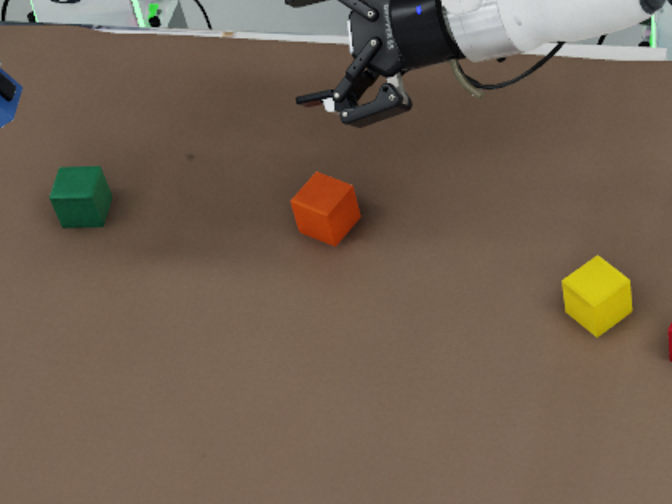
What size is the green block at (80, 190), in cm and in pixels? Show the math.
Actual size ≈ 6.6 cm
Edges: (80, 166), (80, 227)
Size in pixels = 227 - 166 = 61 px
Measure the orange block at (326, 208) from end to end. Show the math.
Actual size ≈ 6.8 cm
Edges: (302, 187), (350, 229)
Size in pixels = √((350 - 302)² + (229 - 187)²) = 64 px
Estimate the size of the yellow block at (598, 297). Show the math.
Actual size ≈ 6.7 cm
Edges: (577, 269), (617, 322)
Size in pixels = √((617 - 577)² + (322 - 269)²) = 66 px
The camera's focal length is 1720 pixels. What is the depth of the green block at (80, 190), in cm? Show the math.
Depth = focal length × actual size / size in pixels = 1720 × 6.6 / 61 = 186.1 cm
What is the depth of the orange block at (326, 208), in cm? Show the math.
Depth = focal length × actual size / size in pixels = 1720 × 6.8 / 64 = 182.8 cm
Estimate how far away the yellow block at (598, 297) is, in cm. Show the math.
Depth = focal length × actual size / size in pixels = 1720 × 6.7 / 66 = 174.6 cm
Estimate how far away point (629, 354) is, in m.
1.703
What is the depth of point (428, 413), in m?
1.686
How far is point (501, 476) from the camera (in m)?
1.629
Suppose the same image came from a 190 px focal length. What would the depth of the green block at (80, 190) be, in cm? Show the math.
Depth = focal length × actual size / size in pixels = 190 × 6.6 / 61 = 20.6 cm
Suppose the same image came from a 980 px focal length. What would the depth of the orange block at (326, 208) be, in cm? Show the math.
Depth = focal length × actual size / size in pixels = 980 × 6.8 / 64 = 104.1 cm
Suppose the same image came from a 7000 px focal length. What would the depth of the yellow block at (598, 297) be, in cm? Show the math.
Depth = focal length × actual size / size in pixels = 7000 × 6.7 / 66 = 710.6 cm
